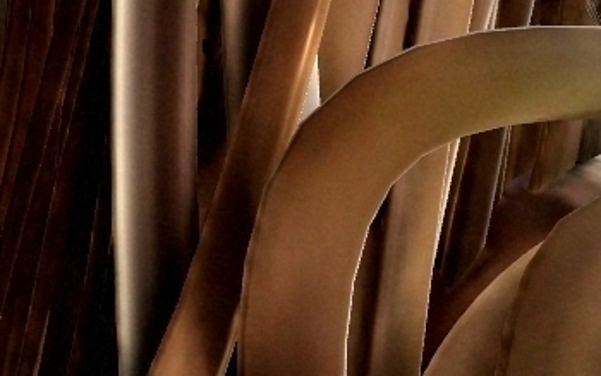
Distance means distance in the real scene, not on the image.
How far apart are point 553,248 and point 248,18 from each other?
0.238ft

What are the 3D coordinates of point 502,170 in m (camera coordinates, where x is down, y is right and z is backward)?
(-0.005, 0.053, -0.217)

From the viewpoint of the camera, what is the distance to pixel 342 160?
5.36 inches

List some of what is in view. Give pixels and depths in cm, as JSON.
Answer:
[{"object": "long brown strip", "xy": [206, 330], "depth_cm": 14.7}]

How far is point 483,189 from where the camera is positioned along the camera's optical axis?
0.204 metres

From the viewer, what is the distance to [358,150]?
137mm

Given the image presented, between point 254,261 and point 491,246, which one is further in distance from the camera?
point 491,246

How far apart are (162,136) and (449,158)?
0.070m

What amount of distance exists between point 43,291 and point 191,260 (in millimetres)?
40

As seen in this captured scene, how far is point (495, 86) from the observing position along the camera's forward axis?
14.7 cm

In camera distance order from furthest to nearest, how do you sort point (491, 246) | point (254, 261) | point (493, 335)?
point (491, 246), point (493, 335), point (254, 261)

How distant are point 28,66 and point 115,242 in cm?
8.6

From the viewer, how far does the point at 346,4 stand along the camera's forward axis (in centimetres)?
17.4

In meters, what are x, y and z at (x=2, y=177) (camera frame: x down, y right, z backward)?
(-0.003, -0.084, -0.214)

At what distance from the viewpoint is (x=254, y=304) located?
138mm

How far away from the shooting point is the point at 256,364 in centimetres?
13.9

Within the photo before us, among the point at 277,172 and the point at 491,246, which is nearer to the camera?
the point at 277,172

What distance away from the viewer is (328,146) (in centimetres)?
13.7
